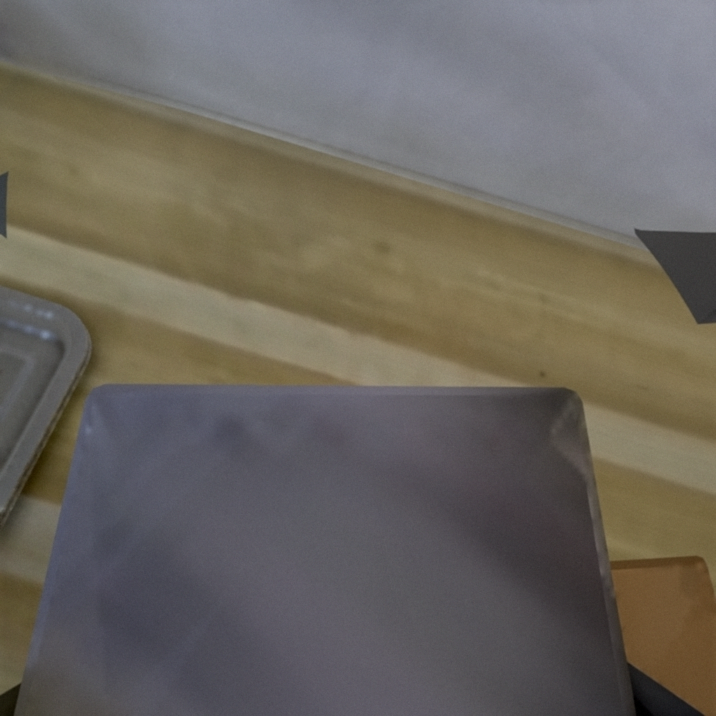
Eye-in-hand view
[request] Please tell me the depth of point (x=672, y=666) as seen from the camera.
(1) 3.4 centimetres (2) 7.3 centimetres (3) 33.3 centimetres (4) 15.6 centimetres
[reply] (4) 15.6 centimetres
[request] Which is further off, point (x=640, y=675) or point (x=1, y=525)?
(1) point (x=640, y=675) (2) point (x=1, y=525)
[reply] (2) point (x=1, y=525)
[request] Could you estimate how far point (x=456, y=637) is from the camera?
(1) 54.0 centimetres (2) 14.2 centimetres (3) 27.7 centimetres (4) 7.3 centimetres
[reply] (4) 7.3 centimetres
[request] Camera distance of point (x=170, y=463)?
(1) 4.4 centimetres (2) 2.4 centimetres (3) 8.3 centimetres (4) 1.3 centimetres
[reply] (3) 8.3 centimetres
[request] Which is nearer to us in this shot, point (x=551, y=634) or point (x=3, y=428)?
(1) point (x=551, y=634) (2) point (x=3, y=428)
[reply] (1) point (x=551, y=634)
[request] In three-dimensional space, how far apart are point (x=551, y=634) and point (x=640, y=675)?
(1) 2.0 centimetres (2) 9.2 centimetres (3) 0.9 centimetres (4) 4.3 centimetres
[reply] (1) 2.0 centimetres
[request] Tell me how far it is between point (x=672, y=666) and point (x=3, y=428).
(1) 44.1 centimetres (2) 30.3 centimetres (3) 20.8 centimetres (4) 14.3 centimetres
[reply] (1) 44.1 centimetres
